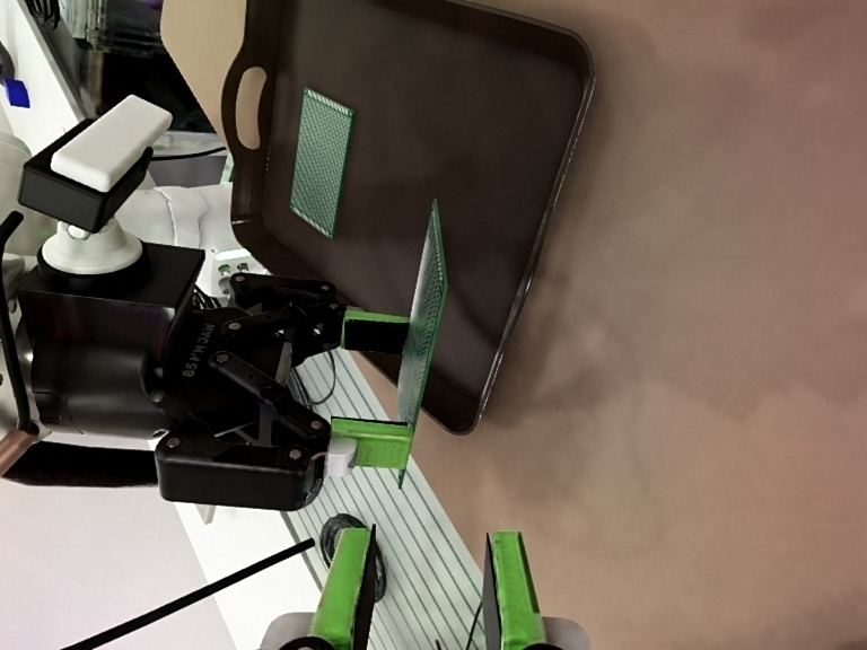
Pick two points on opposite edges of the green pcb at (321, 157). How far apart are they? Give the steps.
Actual size ≈ 11.9 cm
Opposite edges: (313, 226), (329, 99)
Size in pixels = √((329 − 313)² + (226 − 99)²) = 128 px
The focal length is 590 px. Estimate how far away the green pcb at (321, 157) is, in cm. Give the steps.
Depth = focal length × actual size / size in pixels = 590 × 11.9 / 128 = 54.9 cm
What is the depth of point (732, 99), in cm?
29.6
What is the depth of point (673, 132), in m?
0.32
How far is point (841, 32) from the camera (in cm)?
26.0
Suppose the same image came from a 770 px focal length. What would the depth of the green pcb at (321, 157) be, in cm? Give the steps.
Depth = focal length × actual size / size in pixels = 770 × 11.9 / 128 = 71.6 cm
